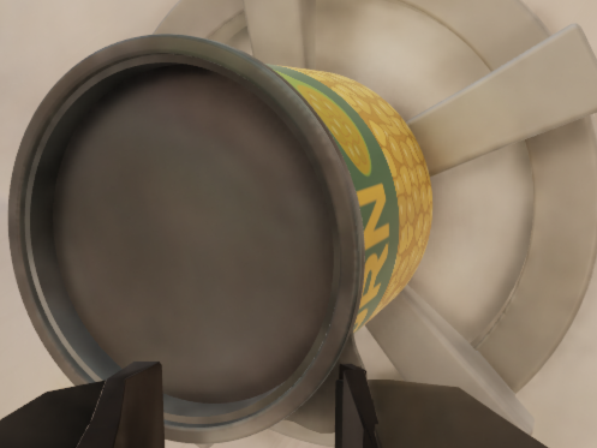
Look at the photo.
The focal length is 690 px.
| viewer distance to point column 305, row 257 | 4 in |
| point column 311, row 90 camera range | 5 in |
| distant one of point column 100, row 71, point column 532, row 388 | Point column 532, row 388 |
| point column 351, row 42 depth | 7 in |
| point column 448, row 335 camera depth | 6 in |
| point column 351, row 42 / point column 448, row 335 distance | 3 in |
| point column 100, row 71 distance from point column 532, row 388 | 5 in |
